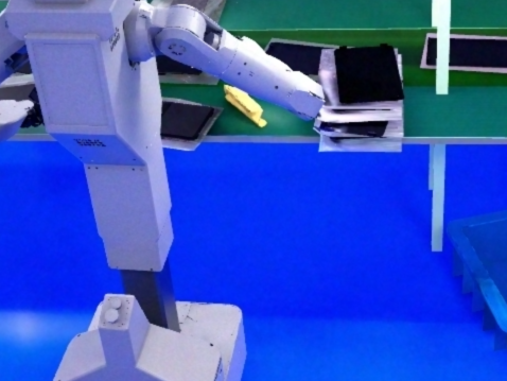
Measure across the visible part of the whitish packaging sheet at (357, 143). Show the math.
Real size: about 26.4 cm
Endpoints: (319, 143), (401, 143)
Size in the image = 401 - 319 = 82 px
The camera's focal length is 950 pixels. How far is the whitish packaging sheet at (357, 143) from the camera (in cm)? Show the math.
Depth = focal length * real size / size in the image = 950 * 26.4 / 82 = 305.9 cm
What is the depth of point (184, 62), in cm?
243.8
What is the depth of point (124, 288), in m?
2.873
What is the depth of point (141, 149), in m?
2.535
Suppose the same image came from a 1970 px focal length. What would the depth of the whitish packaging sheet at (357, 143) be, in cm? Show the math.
Depth = focal length * real size / size in the image = 1970 * 26.4 / 82 = 634.2 cm
